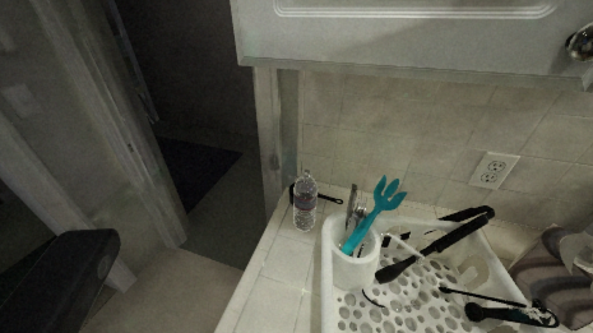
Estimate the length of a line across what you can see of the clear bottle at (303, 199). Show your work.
Real size ~ 6.0 cm
Edge pixels: (293, 199), (317, 199)
Size in pixels = 317 - 293 = 24 px
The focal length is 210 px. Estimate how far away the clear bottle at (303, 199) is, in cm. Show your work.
Depth = focal length * real size / size in pixels = 210 * 6.0 / 24 = 52.5 cm
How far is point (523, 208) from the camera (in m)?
0.579
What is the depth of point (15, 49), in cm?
72.5
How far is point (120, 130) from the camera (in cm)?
99.5
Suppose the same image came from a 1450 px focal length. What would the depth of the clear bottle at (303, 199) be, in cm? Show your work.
Depth = focal length * real size / size in pixels = 1450 * 6.0 / 24 = 362.5 cm
